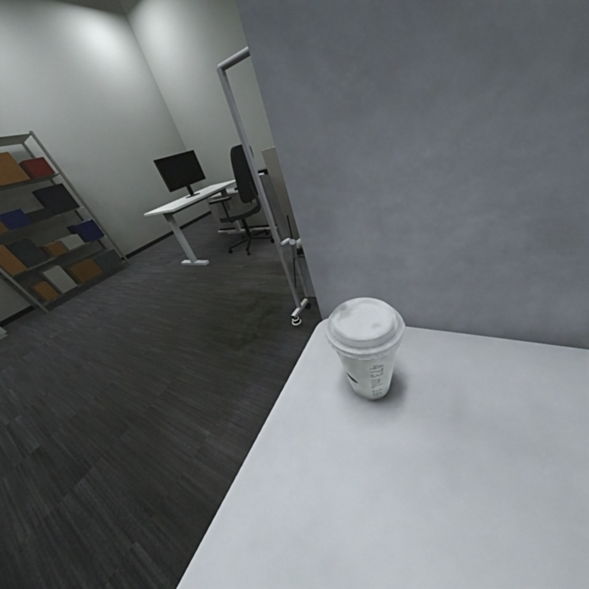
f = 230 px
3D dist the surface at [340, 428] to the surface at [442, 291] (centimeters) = 24.0
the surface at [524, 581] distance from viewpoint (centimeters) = 17.8
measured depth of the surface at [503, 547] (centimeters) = 19.3
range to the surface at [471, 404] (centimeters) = 28.3
